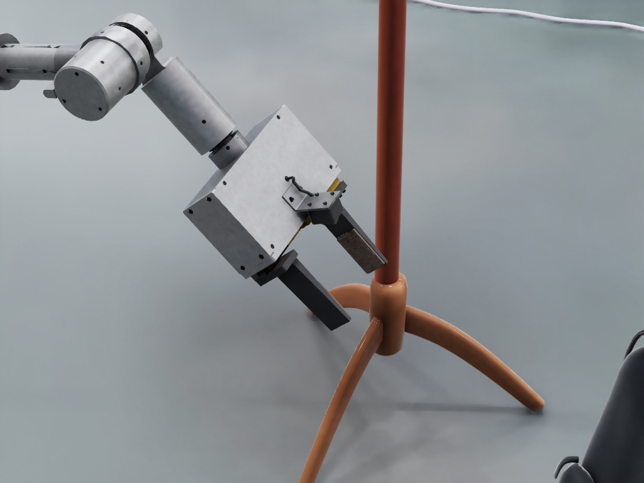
Q1. Depth of the long white cord @ (543, 17) from the viewer? Tell me briefly.
A1. Relative to the camera, the long white cord @ (543, 17) sits at a depth of 301 cm.

Q2. How far apart, point to point, are the red-brown wooden coat rack @ (389, 114) and point (463, 111)? Tell me briefly.
A2. The distance of the red-brown wooden coat rack @ (389, 114) from point (463, 111) is about 92 cm.

Q3. am i right that point (428, 35) is further from camera than the red-brown wooden coat rack @ (389, 114)
(Y/N)
A3. Y

Q4. How far back from the lens is point (422, 143)? Tell me briefly.
A4. From the viewpoint of this photo, point (422, 143) is 269 cm away.

Q5. More than 200 cm between the camera and point (352, 19)? (Y/N)
A5. Y

